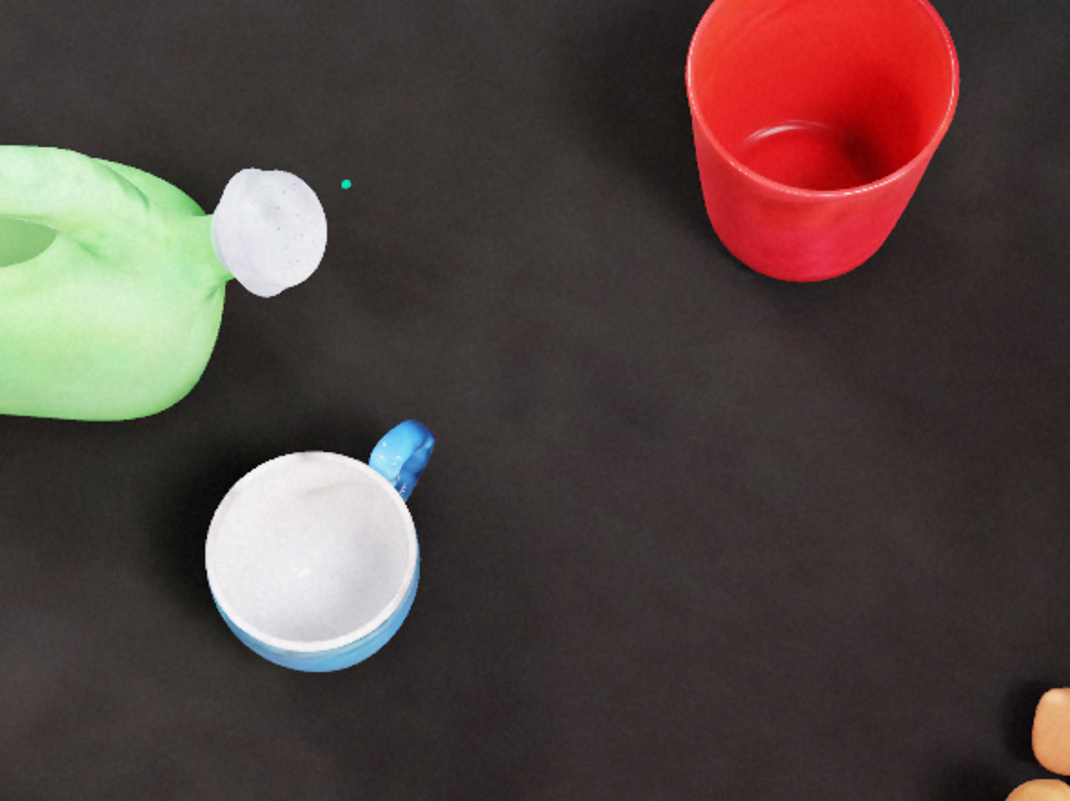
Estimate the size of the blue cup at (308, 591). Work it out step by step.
Actual size ≈ 6.2 cm
Edge pixels: (299, 670), (325, 452)
Size in pixels = √((325 - 299)² + (670 - 452)²) = 220 px
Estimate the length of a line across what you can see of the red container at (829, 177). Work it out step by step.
Actual size ≈ 6.9 cm
Edge pixels: (693, 140), (940, 140)
Size in pixels = 940 - 693 = 247 px
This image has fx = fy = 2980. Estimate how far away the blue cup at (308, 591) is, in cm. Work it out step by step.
Distance from the camera = focal length · actual size / size in pixels = 2980 · 6.2 / 220 = 84.0 cm
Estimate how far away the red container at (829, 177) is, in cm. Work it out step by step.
Distance from the camera = focal length · actual size / size in pixels = 2980 · 6.9 / 247 = 83.2 cm
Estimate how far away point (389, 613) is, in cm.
82.7
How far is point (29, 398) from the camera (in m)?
0.88
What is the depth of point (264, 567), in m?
0.88
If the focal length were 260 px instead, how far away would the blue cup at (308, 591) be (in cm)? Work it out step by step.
Distance from the camera = focal length · actual size / size in pixels = 260 · 6.2 / 220 = 7.3 cm
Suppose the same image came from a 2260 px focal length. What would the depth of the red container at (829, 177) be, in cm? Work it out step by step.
Distance from the camera = focal length · actual size / size in pixels = 2260 · 6.9 / 247 = 63.1 cm
